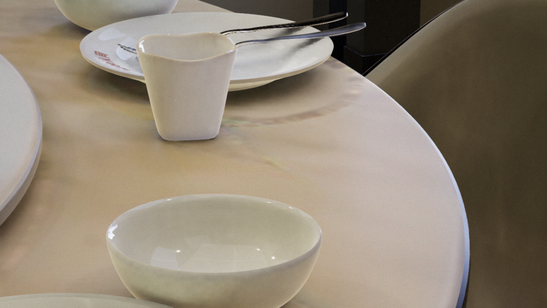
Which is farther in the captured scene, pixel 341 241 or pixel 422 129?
pixel 422 129

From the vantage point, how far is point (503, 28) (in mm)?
1683

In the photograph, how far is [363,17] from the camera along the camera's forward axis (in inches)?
80.03

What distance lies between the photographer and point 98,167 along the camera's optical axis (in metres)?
1.174

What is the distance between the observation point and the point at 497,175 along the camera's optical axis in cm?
170.8

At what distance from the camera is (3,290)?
977 mm

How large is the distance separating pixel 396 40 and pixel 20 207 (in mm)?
1021

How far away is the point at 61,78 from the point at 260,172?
268 mm

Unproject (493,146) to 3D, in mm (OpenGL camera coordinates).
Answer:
(218, 7, -1709)

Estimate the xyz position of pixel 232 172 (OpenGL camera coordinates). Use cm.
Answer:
(-2.8, -1.3, -116.6)

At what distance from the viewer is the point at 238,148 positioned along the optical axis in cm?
121.4

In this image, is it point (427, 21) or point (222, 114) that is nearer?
point (222, 114)

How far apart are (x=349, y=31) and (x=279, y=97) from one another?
4.72 inches

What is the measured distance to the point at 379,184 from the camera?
1.146 meters

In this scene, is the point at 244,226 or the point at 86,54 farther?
the point at 86,54

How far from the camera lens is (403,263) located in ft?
3.343
